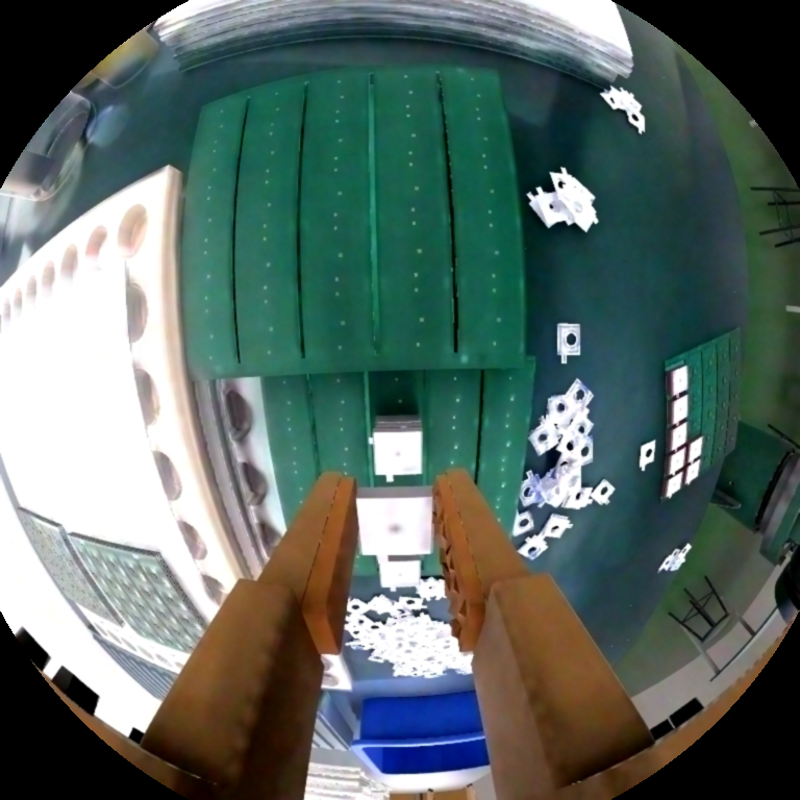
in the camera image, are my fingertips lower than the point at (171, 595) No.
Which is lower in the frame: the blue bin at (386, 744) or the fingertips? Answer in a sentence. In the frame, the blue bin at (386, 744) appears lower than the fingertips.
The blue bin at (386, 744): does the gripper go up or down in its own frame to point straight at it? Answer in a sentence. It's down.
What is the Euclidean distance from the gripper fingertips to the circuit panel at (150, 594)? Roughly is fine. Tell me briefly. About 20 cm.
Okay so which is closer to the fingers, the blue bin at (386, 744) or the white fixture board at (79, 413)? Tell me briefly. Should be the white fixture board.
